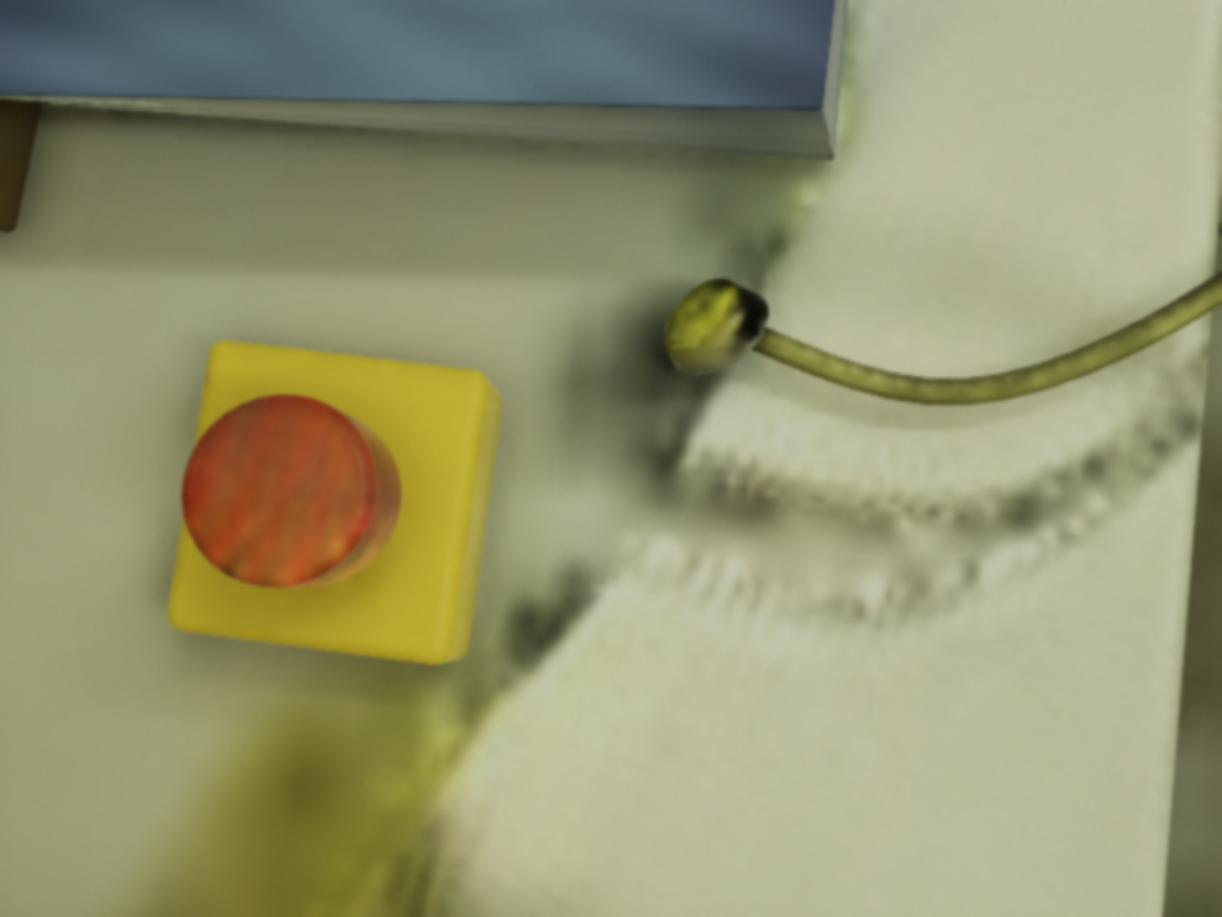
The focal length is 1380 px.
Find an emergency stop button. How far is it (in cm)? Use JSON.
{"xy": [325, 524], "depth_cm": 26.8}
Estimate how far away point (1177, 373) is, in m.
0.348
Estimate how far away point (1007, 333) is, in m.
0.352
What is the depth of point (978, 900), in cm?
33.6
